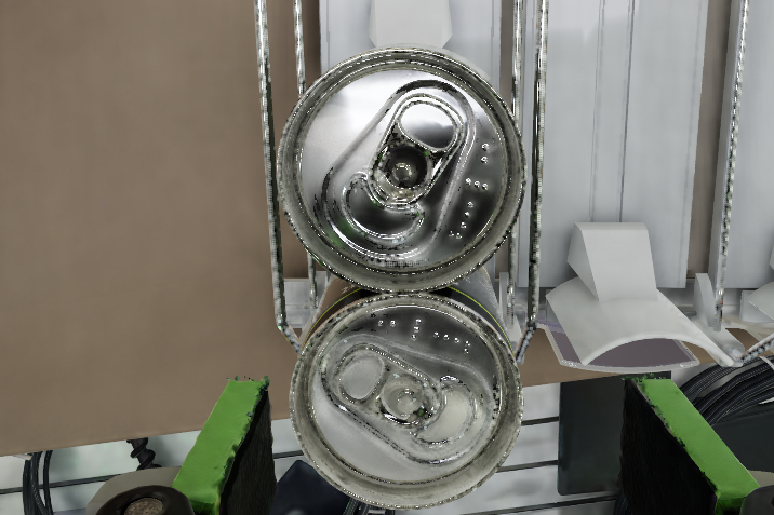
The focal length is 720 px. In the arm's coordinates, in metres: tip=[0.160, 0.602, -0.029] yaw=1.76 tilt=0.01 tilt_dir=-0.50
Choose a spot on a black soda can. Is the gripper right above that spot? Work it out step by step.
Black soda can: at (355, 387)
Where the gripper would land: (443, 375)
Offset right in the picture ≈ -0.020 m
Offset up in the picture ≈ -0.003 m
Picture right, in the arm's axes = (cos(yaw), sin(yaw)) = (cos(1.76), sin(1.76)) = (-0.188, 0.982)
Picture up, in the arm's axes = (-sin(yaw), cos(yaw)) = (-0.982, -0.188)
Move = offset right * picture right + offset up * picture up = -0.020 * (-0.188, 0.982) + (-0.003) * (-0.982, -0.188) = (0.007, -0.019) m
Target = tip + move = (0.160, 0.602) + (0.007, -0.019) = (0.167, 0.583) m
Distance to move = sqrt(0.007^2 + (-0.019)^2) = 0.02025 m
Lined up (within 0.02 m)? 0.02025 >= 0.02, so no
